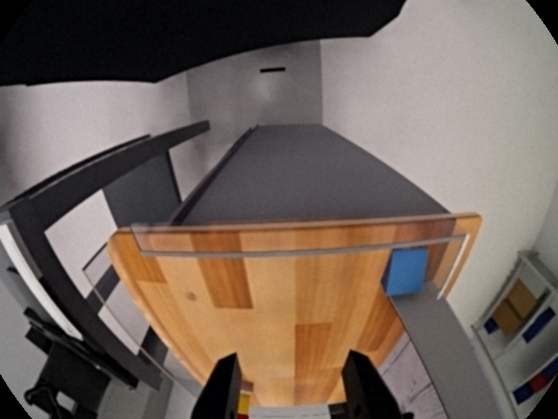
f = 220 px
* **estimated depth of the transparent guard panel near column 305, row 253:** 3.9 inches
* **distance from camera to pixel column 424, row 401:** 4.5 inches
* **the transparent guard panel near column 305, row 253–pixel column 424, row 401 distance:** 7.4 inches
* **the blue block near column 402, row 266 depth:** 5.0 inches
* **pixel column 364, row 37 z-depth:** 23.1 inches
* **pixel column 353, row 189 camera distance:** 7.7 inches
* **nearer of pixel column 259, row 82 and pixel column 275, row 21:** pixel column 275, row 21
